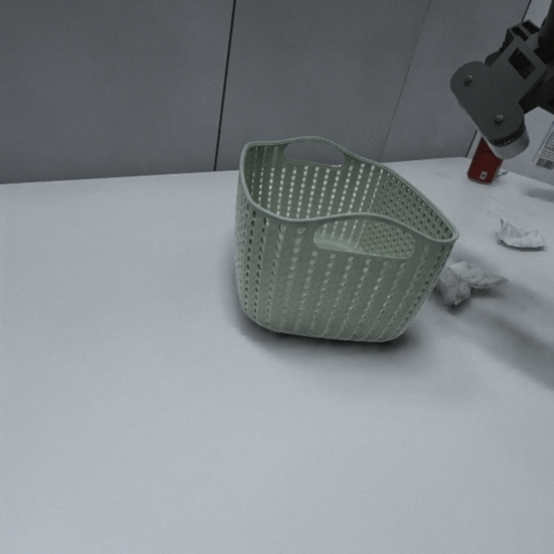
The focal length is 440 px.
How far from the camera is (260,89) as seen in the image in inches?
24.37

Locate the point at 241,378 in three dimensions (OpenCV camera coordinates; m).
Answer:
(-0.021, 0.062, 0.267)

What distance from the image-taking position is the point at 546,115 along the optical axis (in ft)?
3.342

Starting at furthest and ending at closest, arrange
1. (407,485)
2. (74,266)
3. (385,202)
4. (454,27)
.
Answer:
1. (454,27)
2. (385,202)
3. (74,266)
4. (407,485)

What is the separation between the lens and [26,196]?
0.441 m

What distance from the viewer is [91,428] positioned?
216mm

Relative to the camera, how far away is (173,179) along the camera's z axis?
1.868ft

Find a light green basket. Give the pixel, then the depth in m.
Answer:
(396, 248), 0.385 m

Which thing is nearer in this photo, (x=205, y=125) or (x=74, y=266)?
(x=74, y=266)

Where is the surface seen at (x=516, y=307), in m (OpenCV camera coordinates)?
(0.231, 0.030, 0.421)

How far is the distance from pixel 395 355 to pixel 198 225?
0.801 feet

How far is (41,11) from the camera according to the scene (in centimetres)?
41.5

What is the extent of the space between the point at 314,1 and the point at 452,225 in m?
0.466

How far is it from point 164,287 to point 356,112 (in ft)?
1.866

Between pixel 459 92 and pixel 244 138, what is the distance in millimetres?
364

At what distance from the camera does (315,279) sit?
0.270m

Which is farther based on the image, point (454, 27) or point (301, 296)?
point (454, 27)

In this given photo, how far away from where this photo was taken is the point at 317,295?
27.8cm

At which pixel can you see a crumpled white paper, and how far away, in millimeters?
(453, 277), 404 millimeters
